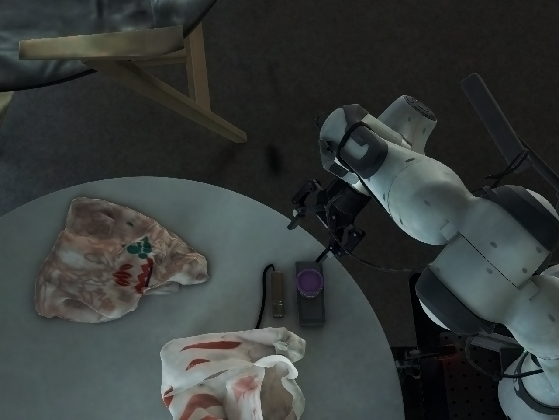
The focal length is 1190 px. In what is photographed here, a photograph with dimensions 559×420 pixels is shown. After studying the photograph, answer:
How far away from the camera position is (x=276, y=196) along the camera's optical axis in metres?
3.175

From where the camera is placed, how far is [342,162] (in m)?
1.840

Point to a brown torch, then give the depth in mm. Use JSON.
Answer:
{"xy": [276, 293], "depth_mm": 2279}

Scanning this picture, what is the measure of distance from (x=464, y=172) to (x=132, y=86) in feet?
3.075

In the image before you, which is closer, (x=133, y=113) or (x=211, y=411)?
(x=211, y=411)

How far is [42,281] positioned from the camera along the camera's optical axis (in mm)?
2271

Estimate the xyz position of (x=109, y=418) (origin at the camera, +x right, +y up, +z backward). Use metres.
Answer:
(-0.317, -0.388, -2.214)

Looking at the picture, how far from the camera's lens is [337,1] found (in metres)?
3.393

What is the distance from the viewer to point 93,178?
319.4 centimetres

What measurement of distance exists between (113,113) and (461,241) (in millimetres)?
1865

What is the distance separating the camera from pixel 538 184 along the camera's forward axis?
318.8cm

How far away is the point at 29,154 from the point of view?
10.566ft

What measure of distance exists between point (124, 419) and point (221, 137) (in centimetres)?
119.0

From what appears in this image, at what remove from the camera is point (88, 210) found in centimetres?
236.6

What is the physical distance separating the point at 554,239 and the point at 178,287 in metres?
0.950

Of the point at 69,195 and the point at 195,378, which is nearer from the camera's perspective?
the point at 195,378

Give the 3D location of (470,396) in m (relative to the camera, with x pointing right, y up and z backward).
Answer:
(0.348, -0.338, -2.159)

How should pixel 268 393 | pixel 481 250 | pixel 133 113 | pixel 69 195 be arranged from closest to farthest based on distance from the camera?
pixel 481 250
pixel 268 393
pixel 69 195
pixel 133 113
